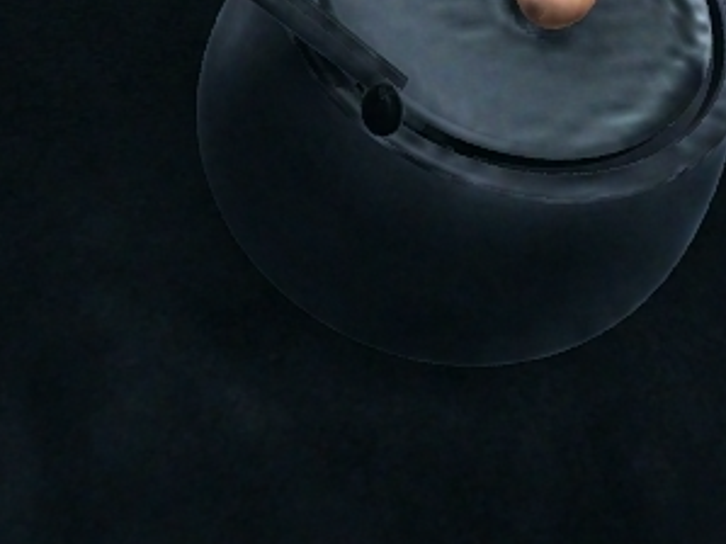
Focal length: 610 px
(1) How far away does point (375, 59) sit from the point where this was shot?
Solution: 3 inches.
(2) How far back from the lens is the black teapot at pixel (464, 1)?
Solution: 4 inches.
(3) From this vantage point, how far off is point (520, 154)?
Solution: 3 inches.
